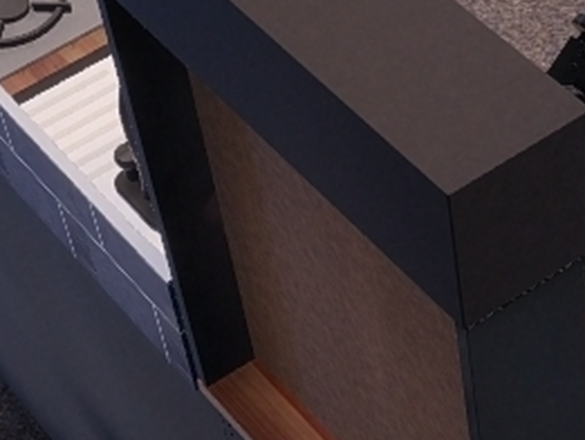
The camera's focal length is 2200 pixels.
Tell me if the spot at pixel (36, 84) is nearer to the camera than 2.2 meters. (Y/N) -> Y
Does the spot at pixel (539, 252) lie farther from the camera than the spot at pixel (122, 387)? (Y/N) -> N
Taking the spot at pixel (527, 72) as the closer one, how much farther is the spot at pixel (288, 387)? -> 0.458 meters
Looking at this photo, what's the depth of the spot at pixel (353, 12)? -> 1.020 meters
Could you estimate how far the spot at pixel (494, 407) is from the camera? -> 1.042 meters
